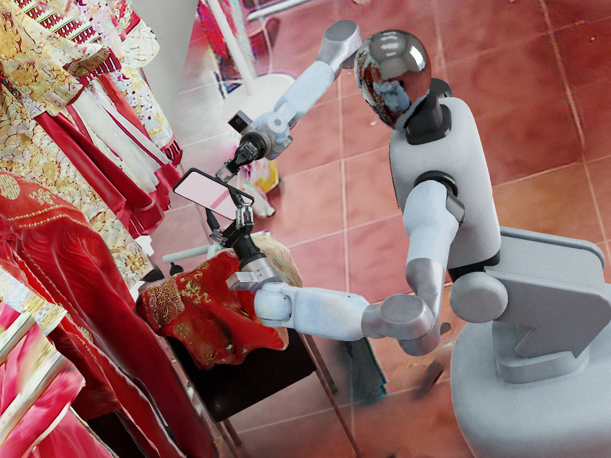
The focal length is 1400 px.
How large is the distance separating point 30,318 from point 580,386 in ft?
5.202

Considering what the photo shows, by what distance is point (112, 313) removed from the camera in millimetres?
3307

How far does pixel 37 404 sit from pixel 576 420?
1.531 meters

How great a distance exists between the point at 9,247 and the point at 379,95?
887mm

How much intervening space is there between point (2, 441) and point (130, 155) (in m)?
1.270

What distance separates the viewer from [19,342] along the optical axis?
2.516 meters

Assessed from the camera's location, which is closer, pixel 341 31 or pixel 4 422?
pixel 4 422

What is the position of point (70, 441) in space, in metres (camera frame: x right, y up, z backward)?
(-0.460, -0.415, -2.733)

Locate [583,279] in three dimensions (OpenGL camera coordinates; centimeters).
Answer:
(69.1, -12.7, -347.2)

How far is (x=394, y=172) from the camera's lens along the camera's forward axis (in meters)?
3.243

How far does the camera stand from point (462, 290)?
11.165ft

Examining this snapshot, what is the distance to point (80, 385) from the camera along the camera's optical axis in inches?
101.19

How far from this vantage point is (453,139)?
319.0cm

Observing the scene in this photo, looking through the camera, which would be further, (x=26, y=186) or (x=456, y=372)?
(x=456, y=372)

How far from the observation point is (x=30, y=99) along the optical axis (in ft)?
10.548

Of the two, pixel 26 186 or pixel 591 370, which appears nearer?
pixel 26 186

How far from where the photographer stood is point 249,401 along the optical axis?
362.8cm
